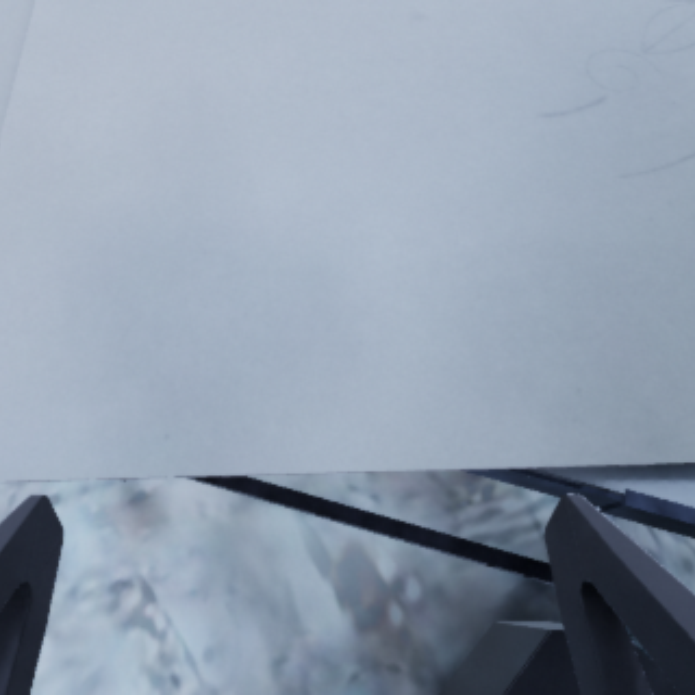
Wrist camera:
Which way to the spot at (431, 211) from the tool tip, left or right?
Right.

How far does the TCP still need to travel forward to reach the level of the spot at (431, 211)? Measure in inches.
About 10.0 inches.

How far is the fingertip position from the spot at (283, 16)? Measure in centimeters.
About 41.7 centimeters.

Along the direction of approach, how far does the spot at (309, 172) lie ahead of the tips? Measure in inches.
About 11.1 inches.

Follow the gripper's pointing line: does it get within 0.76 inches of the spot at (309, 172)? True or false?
False.

